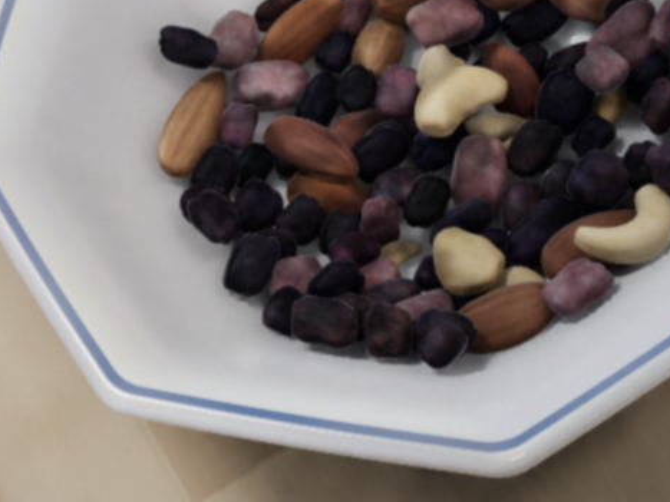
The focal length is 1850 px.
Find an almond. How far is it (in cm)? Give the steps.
Pixel: (312, 139)
Endpoints: (268, 125), (358, 171)
Size in the image = √((358 − 268)² + (171 − 125)²) = 101 px
Real size ≈ 2.0 cm
Depth = focal length × real size / size in the image = 1850 × 2.0 / 101 = 36.6 cm
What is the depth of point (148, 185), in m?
0.37
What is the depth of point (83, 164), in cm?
36.0
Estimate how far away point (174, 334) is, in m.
0.33
